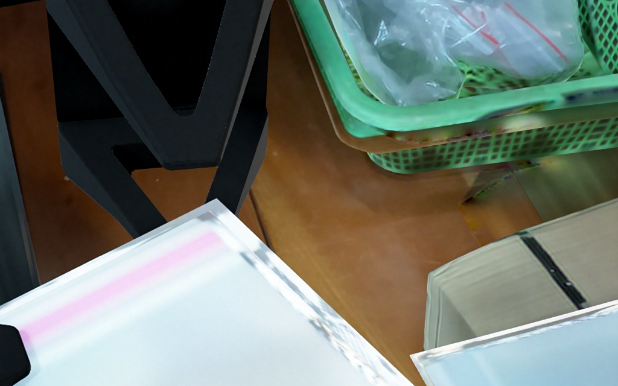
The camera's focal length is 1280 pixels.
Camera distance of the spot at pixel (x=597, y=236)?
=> 645 millimeters
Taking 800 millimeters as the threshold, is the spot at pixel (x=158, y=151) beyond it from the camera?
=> no
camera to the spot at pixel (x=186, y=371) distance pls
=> 312 millimeters
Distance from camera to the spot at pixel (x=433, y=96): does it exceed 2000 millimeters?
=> no
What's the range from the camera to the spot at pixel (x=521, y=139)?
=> 772 millimeters
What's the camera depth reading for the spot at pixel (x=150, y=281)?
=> 332 millimeters
